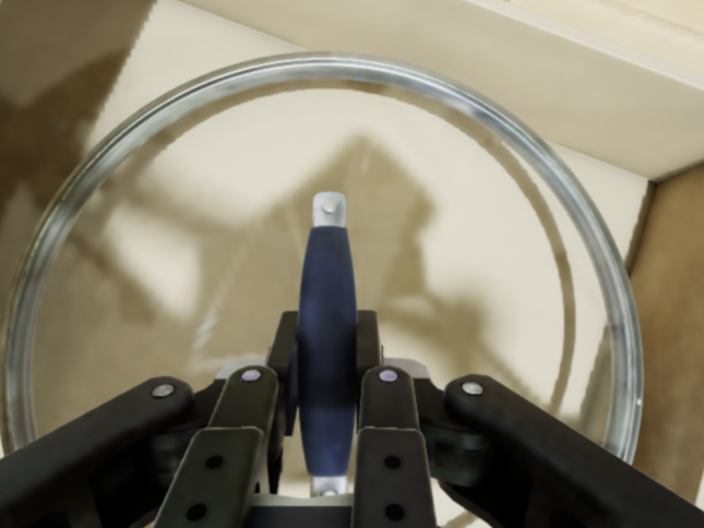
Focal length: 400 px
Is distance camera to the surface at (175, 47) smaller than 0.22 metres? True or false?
false
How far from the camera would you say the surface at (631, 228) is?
That's 27.0 centimetres.
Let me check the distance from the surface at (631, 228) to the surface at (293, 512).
Just about 29.2 centimetres.
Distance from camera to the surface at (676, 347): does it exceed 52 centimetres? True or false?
false
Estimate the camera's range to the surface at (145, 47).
It's 27.6 centimetres away.
